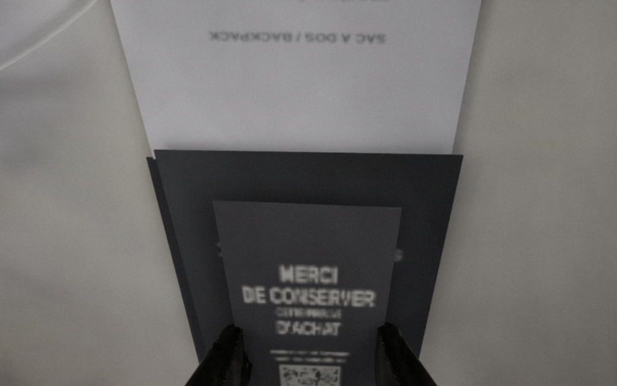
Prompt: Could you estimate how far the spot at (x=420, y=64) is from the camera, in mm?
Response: roughly 80 millimeters

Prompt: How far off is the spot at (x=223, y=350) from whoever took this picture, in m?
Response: roughly 0.084 meters

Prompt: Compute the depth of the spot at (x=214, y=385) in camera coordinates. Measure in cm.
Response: roughly 7.3 centimeters

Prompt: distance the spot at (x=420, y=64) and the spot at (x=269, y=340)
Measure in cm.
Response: roughly 7.6 centimeters

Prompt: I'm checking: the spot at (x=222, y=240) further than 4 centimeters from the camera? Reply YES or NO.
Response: YES

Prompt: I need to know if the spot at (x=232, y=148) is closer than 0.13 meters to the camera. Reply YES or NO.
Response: YES

